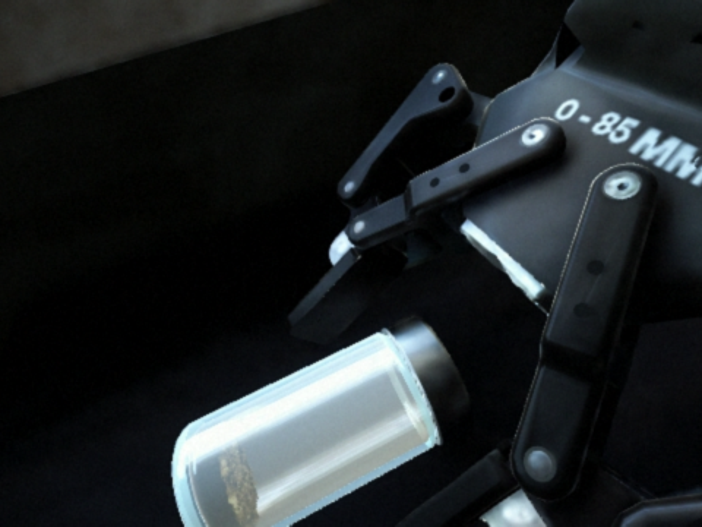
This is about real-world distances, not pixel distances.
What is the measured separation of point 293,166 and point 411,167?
13.6 cm

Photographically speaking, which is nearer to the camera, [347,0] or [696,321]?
[696,321]

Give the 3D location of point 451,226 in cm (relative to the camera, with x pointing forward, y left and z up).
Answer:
(11.6, -3.1, 1.1)

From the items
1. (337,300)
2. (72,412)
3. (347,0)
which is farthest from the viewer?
(347,0)

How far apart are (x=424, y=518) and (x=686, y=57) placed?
10.9 cm

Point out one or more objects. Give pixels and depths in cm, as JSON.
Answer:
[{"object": "clear bottle", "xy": [360, 419], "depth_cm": 11.4}]

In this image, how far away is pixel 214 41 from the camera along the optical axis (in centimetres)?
19.8

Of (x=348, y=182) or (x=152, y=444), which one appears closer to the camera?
(x=348, y=182)

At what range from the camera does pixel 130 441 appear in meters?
0.168

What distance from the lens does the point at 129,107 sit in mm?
204

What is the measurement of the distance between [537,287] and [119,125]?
0.722 ft

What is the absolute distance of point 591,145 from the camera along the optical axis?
8.8 cm

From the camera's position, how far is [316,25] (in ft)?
0.686

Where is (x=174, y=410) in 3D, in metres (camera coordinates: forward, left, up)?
(0.174, 0.079, -0.066)

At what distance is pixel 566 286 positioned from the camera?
0.075 metres

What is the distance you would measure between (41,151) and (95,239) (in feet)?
0.193

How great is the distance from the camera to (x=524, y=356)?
159 millimetres

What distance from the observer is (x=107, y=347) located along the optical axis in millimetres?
207
